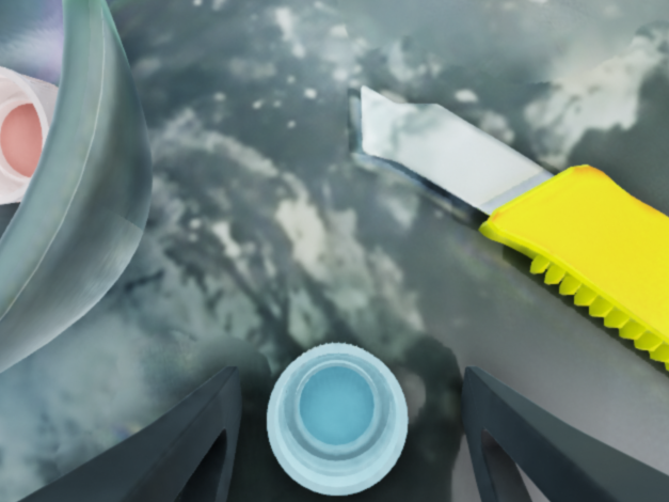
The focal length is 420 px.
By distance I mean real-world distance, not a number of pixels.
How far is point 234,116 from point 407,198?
0.184 feet

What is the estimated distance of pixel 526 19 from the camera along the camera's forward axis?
0.417 ft

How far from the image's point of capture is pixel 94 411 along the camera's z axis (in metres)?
0.111

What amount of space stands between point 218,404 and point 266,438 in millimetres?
28

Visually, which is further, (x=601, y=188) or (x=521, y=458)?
(x=601, y=188)

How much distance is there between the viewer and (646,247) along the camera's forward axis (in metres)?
0.105

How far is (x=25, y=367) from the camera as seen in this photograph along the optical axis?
11.2cm

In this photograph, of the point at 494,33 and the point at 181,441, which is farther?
the point at 494,33

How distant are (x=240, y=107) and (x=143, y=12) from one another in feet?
0.146

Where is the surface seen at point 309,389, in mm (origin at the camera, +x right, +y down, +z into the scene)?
(-6, 35, 108)

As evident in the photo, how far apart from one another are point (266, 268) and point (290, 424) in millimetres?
41

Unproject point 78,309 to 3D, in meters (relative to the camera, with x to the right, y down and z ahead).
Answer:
(-0.049, 0.011, 0.080)

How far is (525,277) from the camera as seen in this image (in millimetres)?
116

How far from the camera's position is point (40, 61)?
0.353ft

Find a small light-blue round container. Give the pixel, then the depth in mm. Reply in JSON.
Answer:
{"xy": [318, 436], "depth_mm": 107}

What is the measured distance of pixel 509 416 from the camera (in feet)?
0.265

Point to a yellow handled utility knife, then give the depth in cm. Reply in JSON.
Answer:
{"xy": [615, 270], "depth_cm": 10.4}

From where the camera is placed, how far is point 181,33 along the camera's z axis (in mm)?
126
